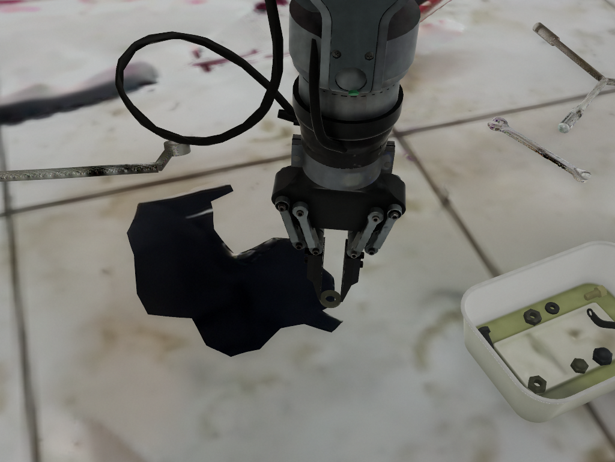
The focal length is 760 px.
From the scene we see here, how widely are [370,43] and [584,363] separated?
15.56 inches

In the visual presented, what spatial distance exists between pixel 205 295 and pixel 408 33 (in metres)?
0.355

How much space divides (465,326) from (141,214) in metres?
0.339

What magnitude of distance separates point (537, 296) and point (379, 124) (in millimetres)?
327

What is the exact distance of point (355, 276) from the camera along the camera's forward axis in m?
0.578

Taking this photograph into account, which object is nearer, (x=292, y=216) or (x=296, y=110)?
(x=296, y=110)

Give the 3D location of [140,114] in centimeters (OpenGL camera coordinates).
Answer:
(-10.9, 7.6, -49.5)

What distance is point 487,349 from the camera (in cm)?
62.2

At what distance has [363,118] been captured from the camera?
1.479ft

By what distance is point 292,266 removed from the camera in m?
0.722

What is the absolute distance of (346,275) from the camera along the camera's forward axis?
1.893 feet

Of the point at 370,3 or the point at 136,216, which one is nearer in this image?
the point at 370,3

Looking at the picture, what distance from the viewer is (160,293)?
2.277ft

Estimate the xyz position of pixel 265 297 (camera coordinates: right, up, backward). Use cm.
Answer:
(-3.8, -6.1, -69.4)

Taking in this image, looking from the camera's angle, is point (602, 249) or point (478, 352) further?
point (602, 249)

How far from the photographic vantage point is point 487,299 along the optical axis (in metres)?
0.674

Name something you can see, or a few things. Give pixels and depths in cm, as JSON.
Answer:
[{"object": "long ring spanner", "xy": [50, 174], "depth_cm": 80.6}, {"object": "black rag", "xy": [223, 311], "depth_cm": 68.2}, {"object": "silver wrench", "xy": [569, 167], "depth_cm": 85.1}]

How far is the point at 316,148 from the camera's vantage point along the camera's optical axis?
47.7 cm
